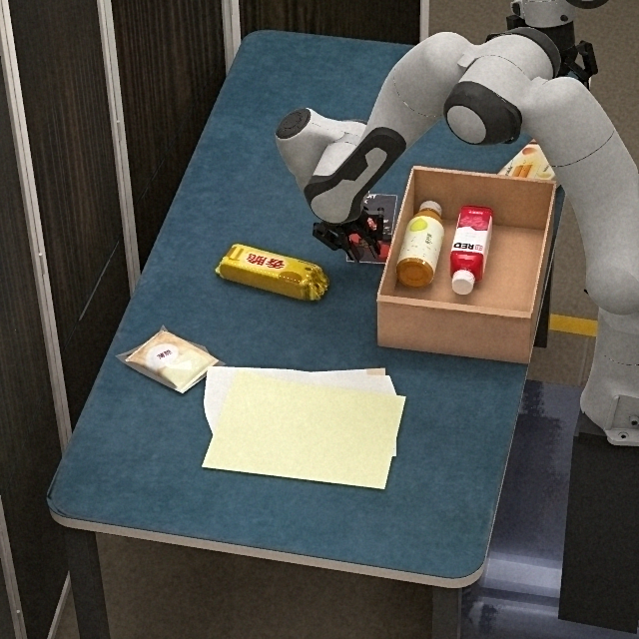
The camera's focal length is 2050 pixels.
The distance from the camera to the beige snack bag near (163, 366) comes out to 3.42 m.
The distance separating the red juice bottle near (480, 230) and the orange juice bottle near (428, 234) is roughly 0.09 m.
The range from the camera to the spot at pixel (363, 333) is 3.51 m.
Measured point to point, the spot at pixel (375, 607) and the white paper sheets near (369, 377) are 0.73 m apart.
Looking through the camera, the red juice bottle near (480, 230) is about 3.60 m away.
The yellow snack packet near (247, 261) appears at a camera distance of 3.59 m.
The image puts the white paper sheets near (369, 377) at a depth of 3.42 m.
